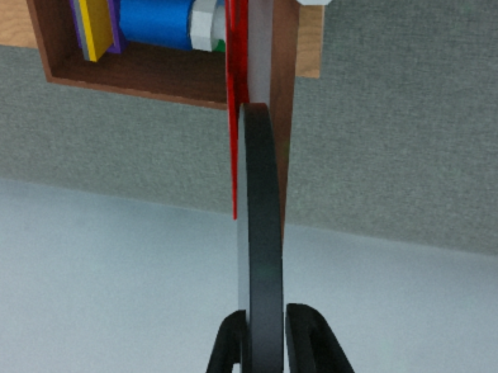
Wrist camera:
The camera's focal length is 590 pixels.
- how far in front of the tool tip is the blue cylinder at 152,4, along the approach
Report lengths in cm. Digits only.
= 20.1
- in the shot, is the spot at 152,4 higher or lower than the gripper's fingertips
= higher
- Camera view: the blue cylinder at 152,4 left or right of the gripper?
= left
